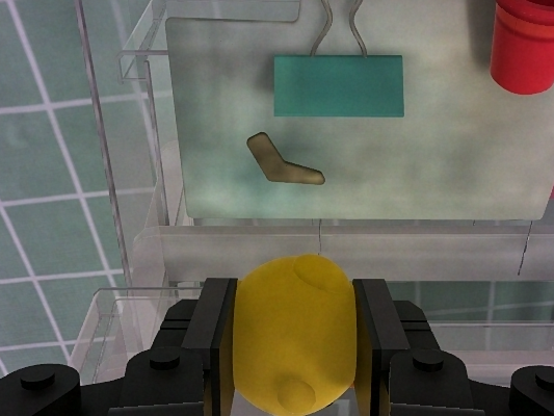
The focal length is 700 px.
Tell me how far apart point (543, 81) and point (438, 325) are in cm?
7.4

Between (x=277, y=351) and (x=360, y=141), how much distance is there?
0.10 m

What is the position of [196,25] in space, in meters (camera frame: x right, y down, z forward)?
(-0.023, -0.053, 0.203)

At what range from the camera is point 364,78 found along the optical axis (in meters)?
0.20

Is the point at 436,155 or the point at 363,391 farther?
the point at 436,155

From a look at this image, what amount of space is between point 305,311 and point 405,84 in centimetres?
10.0

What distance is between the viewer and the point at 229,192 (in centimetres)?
23.8

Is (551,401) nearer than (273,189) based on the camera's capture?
Yes

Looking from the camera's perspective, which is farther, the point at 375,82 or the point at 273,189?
the point at 273,189

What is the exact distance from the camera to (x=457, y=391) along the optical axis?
0.10m

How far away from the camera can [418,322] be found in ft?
0.46

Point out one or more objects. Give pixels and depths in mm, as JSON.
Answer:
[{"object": "round yellow toy", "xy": [278, 319], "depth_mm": 140}, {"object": "bent brown slab", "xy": [266, 157], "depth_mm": 227}, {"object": "teal binder clip", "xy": [304, 82], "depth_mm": 204}]

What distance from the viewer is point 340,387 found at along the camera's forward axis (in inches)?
5.68

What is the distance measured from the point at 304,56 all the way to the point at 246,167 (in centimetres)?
4.5

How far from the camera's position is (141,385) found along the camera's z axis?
0.348 feet

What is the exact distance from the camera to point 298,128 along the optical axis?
0.732ft

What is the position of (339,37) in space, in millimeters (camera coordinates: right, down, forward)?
(18, -50, 205)

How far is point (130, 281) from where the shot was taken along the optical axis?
20.3 cm
